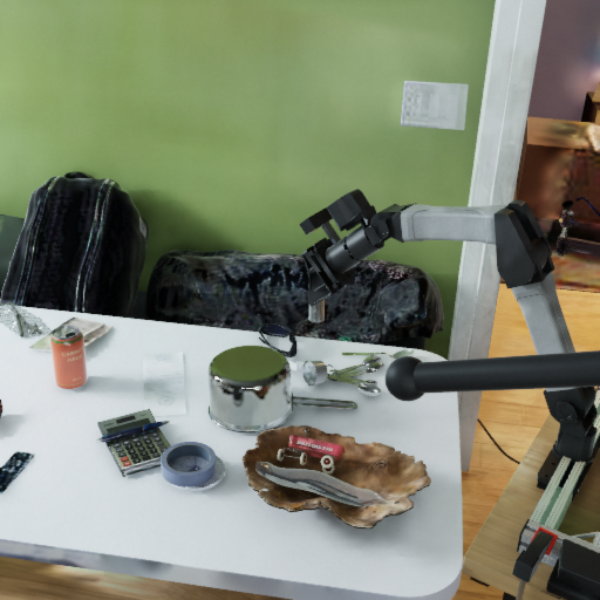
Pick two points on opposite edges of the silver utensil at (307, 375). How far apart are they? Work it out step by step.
True size: about 4.9 cm
Endpoints: (307, 360), (307, 384)
Apparent size = 384 - 360 = 24 px
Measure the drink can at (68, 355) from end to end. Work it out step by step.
True size: about 13.0 cm
Endpoints: (65, 326), (72, 389)
Apparent size = sqrt((72 - 65)^2 + (389 - 326)^2) = 63 px
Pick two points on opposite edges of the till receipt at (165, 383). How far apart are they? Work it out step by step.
True size: about 8.2 cm
Endpoints: (144, 385), (183, 383)
Apparent size = sqrt((183 - 144)^2 + (385 - 383)^2) = 39 px
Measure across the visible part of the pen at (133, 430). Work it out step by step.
True size: about 13.7 cm
Endpoints: (96, 440), (168, 422)
Apparent size = sqrt((168 - 96)^2 + (440 - 422)^2) = 74 px
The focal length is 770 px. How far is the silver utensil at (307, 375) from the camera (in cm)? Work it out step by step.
Distance = focal length * true size / apparent size = 770 * 4.9 / 24 = 157.2 cm
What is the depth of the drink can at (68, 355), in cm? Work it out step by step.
Distance = focal length * true size / apparent size = 770 * 13.0 / 63 = 158.9 cm
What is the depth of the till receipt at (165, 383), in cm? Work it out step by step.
Distance = focal length * true size / apparent size = 770 * 8.2 / 39 = 161.9 cm
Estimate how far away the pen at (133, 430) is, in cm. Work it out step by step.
Distance = focal length * true size / apparent size = 770 * 13.7 / 74 = 142.6 cm
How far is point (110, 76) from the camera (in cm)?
226.2
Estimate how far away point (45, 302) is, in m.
2.025
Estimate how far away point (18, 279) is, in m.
2.061
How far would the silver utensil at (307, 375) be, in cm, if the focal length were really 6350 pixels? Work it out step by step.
Distance = focal length * true size / apparent size = 6350 * 4.9 / 24 = 1296.5 cm
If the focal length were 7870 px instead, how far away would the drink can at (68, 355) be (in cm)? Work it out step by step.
Distance = focal length * true size / apparent size = 7870 * 13.0 / 63 = 1624.0 cm
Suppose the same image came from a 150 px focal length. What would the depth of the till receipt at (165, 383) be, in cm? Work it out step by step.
Distance = focal length * true size / apparent size = 150 * 8.2 / 39 = 31.5 cm
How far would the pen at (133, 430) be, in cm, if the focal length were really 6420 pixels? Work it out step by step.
Distance = focal length * true size / apparent size = 6420 * 13.7 / 74 = 1188.6 cm
